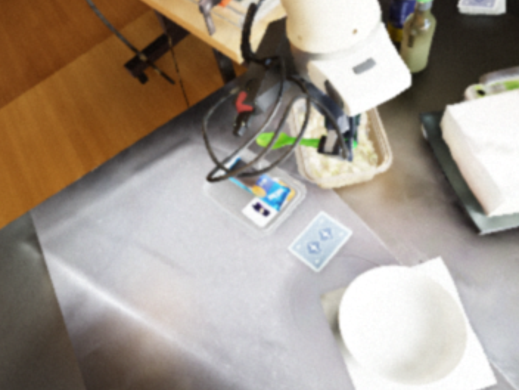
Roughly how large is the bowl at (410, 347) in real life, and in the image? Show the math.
Real span ≈ 15.4 cm
Edges: (403, 265), (403, 386)
Span in pixels = 386 − 265 = 121 px
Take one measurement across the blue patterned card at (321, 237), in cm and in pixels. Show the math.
Real span ≈ 8.7 cm
Edges: (302, 261), (336, 221)
Span in pixels = √((336 − 302)² + (261 − 221)²) = 52 px
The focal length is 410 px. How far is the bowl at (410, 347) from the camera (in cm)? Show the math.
Distance = focal length × real span ÷ span in pixels = 410 × 15.4 ÷ 121 = 52.2 cm
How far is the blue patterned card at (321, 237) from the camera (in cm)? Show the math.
Distance = focal length × real span ÷ span in pixels = 410 × 8.7 ÷ 52 = 68.6 cm
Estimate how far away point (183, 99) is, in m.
1.948
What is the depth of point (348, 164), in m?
0.668
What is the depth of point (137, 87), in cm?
208.1
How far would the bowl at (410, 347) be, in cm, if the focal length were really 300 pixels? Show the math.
Distance = focal length × real span ÷ span in pixels = 300 × 15.4 ÷ 121 = 38.2 cm
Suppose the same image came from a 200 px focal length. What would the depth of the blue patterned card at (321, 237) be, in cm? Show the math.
Distance = focal length × real span ÷ span in pixels = 200 × 8.7 ÷ 52 = 33.5 cm
